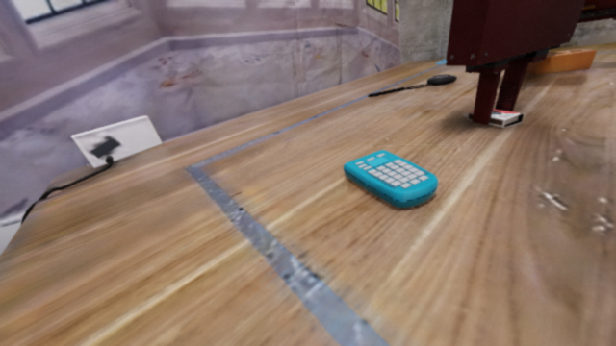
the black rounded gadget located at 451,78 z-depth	23.3 inches.
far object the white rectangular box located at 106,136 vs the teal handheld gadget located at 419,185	The white rectangular box.
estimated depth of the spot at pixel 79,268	8.0 inches.
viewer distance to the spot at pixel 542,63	20.3 inches.
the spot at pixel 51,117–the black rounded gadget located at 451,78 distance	37.1 inches.
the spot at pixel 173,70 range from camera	22.3 inches.
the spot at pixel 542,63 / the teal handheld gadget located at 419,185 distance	24.3 inches.
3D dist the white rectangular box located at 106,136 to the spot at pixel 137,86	5.8 inches.
